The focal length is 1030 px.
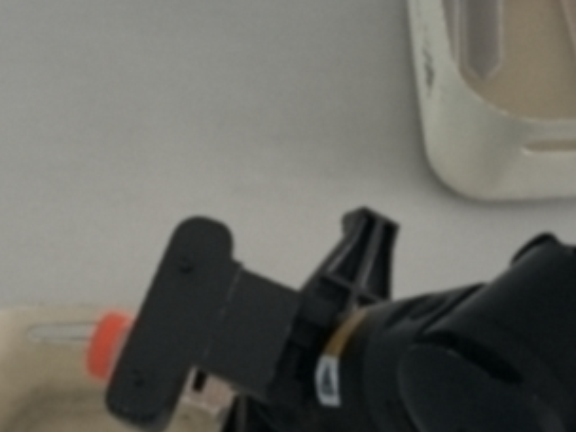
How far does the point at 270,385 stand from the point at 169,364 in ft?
0.124

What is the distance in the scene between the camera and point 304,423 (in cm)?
38.7

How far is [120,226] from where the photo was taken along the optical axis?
0.764 meters

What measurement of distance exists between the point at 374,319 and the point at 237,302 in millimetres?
54

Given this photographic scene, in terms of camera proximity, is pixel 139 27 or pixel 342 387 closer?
pixel 342 387

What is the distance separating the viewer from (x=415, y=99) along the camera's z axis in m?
0.816

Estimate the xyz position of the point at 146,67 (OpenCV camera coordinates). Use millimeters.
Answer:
(-112, -118, 820)

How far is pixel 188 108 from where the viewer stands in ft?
2.644

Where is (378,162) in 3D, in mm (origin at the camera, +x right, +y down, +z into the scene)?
(67, -41, 793)

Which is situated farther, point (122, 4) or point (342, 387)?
point (122, 4)

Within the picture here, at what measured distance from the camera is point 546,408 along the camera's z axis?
0.872 feet

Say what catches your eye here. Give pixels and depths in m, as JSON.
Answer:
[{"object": "blue capped tube", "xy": [476, 2], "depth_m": 0.815}]

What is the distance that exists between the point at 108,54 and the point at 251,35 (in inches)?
4.52

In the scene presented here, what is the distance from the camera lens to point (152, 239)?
2.495 ft

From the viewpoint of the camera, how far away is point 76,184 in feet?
2.547

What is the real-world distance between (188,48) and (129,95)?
0.062 m

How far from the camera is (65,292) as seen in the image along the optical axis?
2.431 feet
